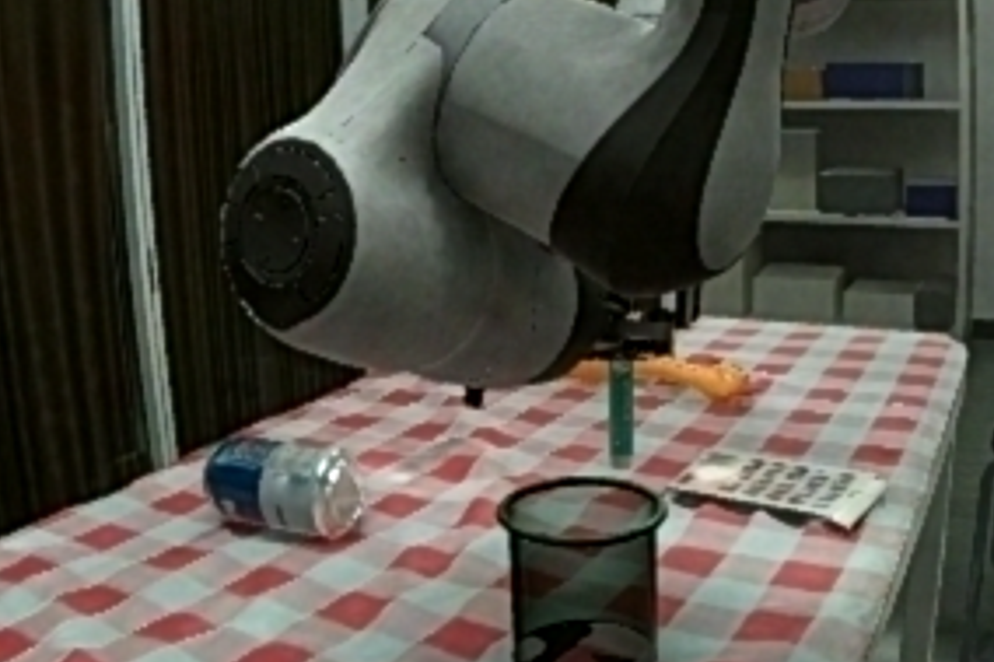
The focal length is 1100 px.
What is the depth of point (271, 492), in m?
0.768
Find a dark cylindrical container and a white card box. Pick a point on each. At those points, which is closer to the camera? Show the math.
Dark cylindrical container: pixel (607, 562), depth: about 53.4 cm
White card box: pixel (789, 488), depth: about 79.2 cm
Comparison: 53.4 < 79.2
Closer to the camera: dark cylindrical container
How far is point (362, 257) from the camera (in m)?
0.384
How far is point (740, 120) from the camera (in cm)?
36.9
